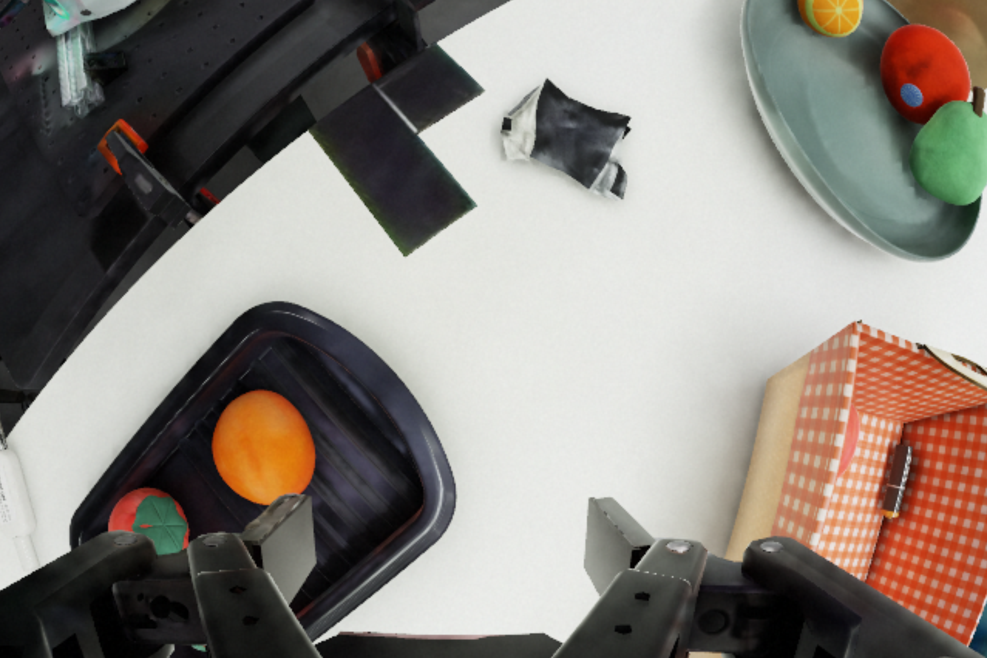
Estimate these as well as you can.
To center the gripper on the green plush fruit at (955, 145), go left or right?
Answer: Right, as far as I can tell.
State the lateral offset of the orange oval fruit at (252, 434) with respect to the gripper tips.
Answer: Probably 9.7 centimeters left.
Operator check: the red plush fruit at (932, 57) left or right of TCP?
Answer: Right!
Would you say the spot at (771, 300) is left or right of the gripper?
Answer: Pretty sure it's right.
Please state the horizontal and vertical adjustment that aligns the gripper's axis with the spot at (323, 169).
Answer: Move the gripper 7.8 centimeters left and 15.4 centimeters up.
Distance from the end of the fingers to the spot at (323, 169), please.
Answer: The spot at (323, 169) is 22.5 centimeters away.
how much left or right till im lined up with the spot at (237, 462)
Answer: Roughly 10.6 centimeters left for the spot at (237, 462).
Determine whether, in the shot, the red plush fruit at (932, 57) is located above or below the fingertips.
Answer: In the shot, the red plush fruit at (932, 57) is above the fingertips.
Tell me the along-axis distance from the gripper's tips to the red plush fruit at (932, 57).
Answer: About 7.0 centimeters.
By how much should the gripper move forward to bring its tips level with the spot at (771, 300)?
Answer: Still 13.0 centimeters.
